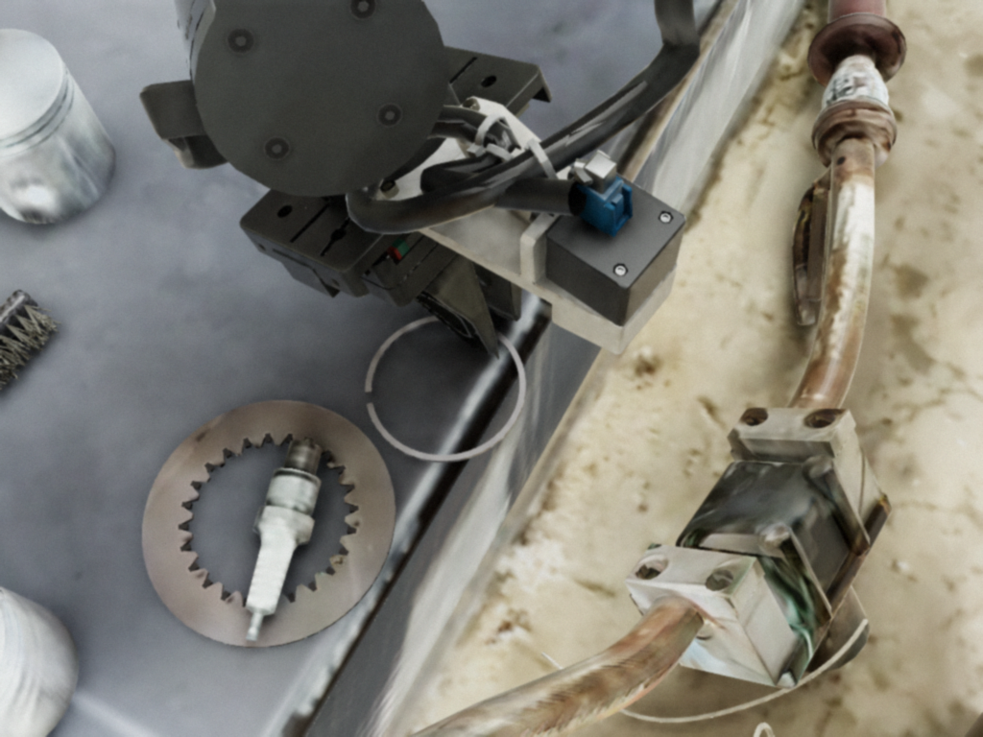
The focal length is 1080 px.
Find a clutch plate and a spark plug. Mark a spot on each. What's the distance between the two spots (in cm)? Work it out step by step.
Clutch plate: at (221, 606), depth ≈ 39.9 cm
Spark plug: at (283, 501), depth ≈ 39.9 cm
Difference across the image ≈ 4.5 cm
Depth difference = 39.9 - 39.9 = 0.0 cm
Total distance = √(difference across the image² + depth difference²) = √(4.5² + 0.0²) = 4.5 cm
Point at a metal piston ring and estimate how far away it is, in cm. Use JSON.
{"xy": [520, 395], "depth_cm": 42.7}
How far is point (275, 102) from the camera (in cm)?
24.0
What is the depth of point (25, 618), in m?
0.360
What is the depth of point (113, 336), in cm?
45.1
